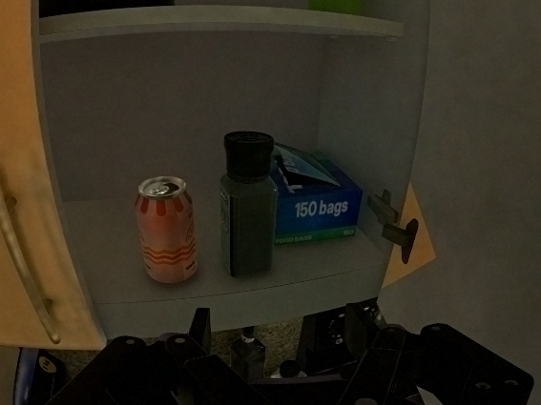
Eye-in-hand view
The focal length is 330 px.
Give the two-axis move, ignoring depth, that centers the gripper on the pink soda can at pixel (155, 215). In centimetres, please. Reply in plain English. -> I'd say 11.3 cm left and 3.8 cm up.
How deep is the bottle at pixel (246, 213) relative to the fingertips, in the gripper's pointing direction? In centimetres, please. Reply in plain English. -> About 19.2 cm along the axis.
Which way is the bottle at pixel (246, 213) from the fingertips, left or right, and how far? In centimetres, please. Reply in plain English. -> Maybe 1.8 cm left.
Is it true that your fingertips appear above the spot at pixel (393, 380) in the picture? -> Yes.
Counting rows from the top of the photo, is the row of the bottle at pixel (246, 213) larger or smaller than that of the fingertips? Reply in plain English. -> The row number is smaller for the bottle at pixel (246, 213).
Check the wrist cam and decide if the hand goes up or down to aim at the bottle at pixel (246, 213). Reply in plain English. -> Shift up, then it points at the bottle at pixel (246, 213).
